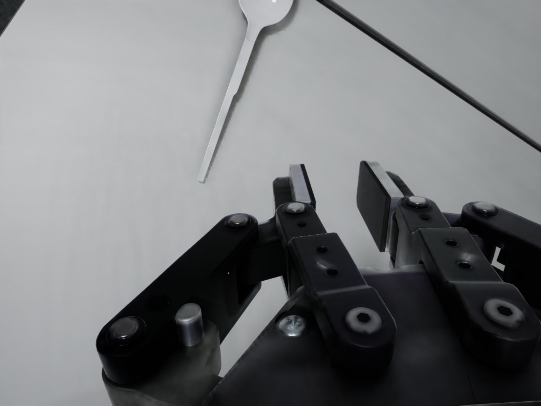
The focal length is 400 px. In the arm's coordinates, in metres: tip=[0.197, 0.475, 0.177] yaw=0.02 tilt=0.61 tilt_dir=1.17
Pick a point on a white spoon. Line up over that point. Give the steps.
White spoon: at (264, 10)
Going straight down, the gripper lands at: (267, 200)
Offset right in the image ≈ 0.006 m
Offset up in the image ≈ 0.129 m
Image right, in the arm's axes = (cos(yaw), sin(yaw)) = (cos(0.02), sin(0.02)) = (1.000, 0.020)
Image up, in the arm's axes = (-sin(yaw), cos(yaw)) = (-0.020, 1.000)
Move = offset right * image right + offset up * image up = 0.006 * (1.000, 0.020) + 0.129 * (-0.020, 1.000) = (0.003, 0.129) m
New position = tip + move = (0.197, 0.475) + (0.003, 0.129) = (0.200, 0.604) m
Length of the move = sqrt(0.003^2 + 0.129^2) = 0.129 m
Lined up to begin with (within 0.02 m)? 0.129 >= 0.02, so no
